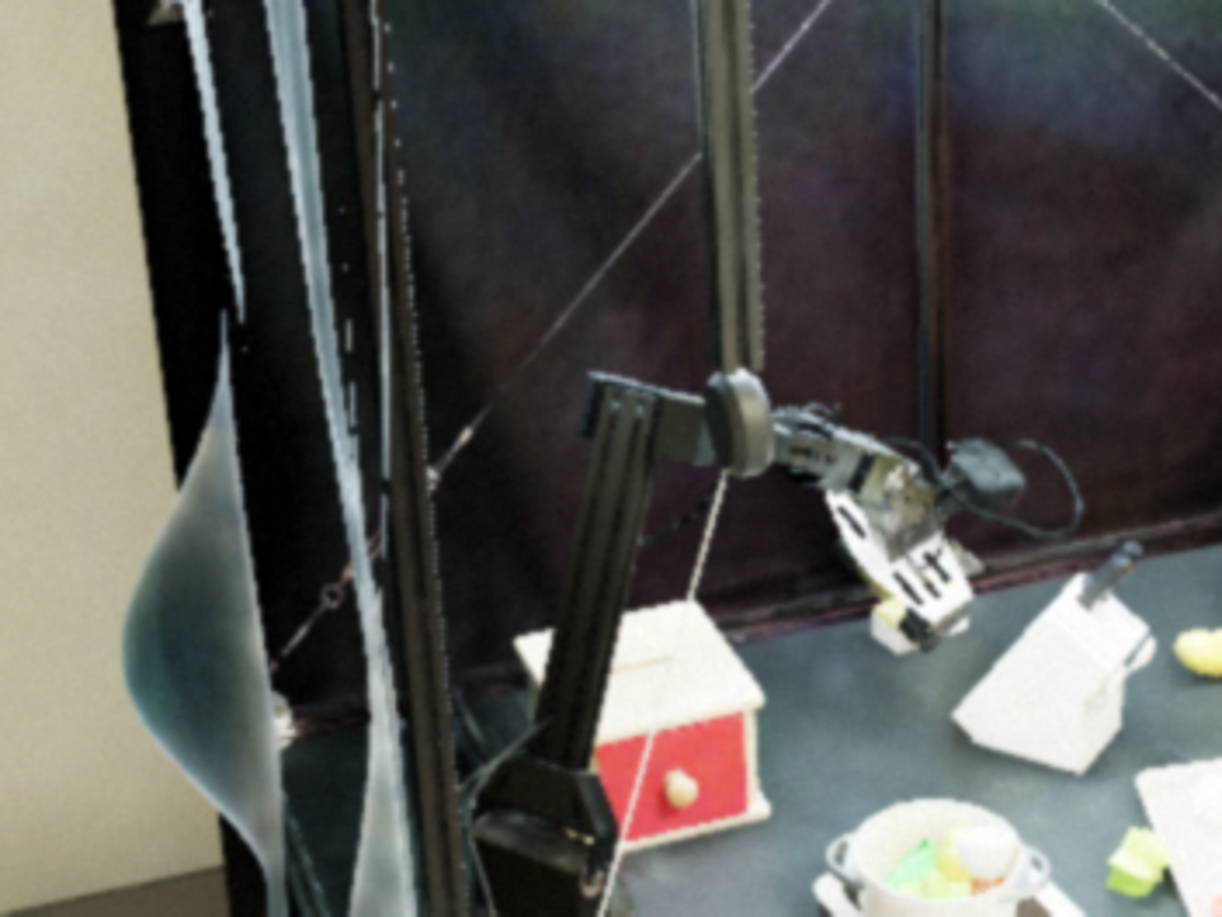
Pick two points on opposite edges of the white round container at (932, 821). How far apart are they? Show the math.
Actual size ≈ 14.8 cm
Opposite edges: (827, 857), (1044, 857)
Size in pixels = 1044 - 827 = 217 px
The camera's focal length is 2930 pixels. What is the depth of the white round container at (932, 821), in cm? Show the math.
Distance from the camera = focal length · actual size / size in pixels = 2930 · 14.8 / 217 = 199.8 cm
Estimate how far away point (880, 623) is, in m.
2.417
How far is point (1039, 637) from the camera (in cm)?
220.0
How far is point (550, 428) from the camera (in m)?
2.344
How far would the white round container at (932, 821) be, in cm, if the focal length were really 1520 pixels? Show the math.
Distance from the camera = focal length · actual size / size in pixels = 1520 · 14.8 / 217 = 103.7 cm
